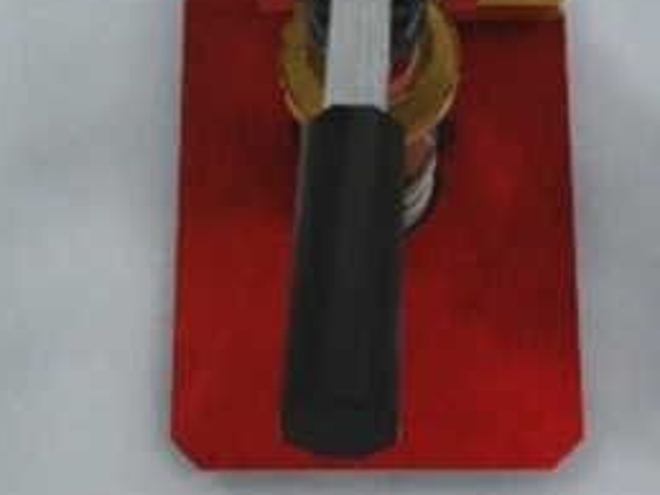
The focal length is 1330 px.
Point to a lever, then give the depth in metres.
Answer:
(352,287), 0.182 metres

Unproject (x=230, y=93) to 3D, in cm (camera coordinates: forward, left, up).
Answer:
(41.6, 3.1, 4.8)

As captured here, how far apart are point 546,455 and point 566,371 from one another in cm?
2.6

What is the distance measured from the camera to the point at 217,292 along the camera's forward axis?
398mm

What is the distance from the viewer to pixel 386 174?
19.6cm

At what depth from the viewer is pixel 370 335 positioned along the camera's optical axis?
7.00 inches

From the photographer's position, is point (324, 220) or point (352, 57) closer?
point (324, 220)

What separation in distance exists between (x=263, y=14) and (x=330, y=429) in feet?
0.870

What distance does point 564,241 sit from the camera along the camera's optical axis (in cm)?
39.9

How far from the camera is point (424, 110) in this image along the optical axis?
31.0cm

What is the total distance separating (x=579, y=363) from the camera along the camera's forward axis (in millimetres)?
388

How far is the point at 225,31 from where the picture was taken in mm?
422

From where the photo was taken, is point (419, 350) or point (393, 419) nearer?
point (393, 419)

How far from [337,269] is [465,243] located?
21.9 centimetres

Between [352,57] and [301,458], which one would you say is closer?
[352,57]

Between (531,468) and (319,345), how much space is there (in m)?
0.218

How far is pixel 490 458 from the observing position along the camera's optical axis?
1.251 feet

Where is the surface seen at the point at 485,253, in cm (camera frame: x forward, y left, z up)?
(39.8, -4.7, -0.2)
